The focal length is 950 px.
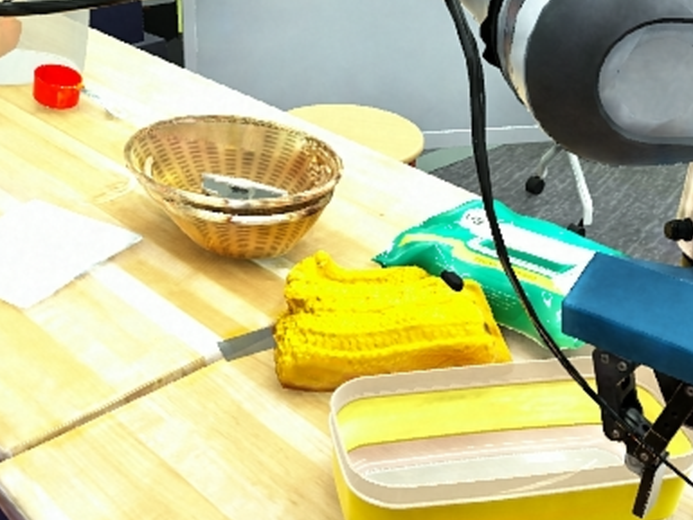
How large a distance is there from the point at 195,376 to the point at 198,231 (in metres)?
0.179

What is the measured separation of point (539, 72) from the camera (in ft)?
1.229

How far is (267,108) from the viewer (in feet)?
4.157

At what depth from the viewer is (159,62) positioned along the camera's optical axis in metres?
1.408

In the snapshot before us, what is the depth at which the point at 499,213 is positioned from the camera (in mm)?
938

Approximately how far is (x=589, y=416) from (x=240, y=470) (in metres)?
0.258

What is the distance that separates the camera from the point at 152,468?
66.5 cm

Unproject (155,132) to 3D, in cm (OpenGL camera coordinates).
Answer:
(-19.4, 13.0, -97.0)

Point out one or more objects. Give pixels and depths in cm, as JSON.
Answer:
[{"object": "white paper napkin", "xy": [2, 256], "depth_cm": 90.0}, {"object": "wicker basket", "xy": [227, 227], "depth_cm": 86.9}]

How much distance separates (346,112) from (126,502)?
1590 mm

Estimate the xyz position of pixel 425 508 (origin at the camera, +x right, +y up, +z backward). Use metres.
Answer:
(0.047, -0.149, -0.570)

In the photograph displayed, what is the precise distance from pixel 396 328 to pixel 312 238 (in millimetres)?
245

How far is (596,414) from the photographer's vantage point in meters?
0.703

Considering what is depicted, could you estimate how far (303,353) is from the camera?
0.731 m

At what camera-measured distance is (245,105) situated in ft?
4.182
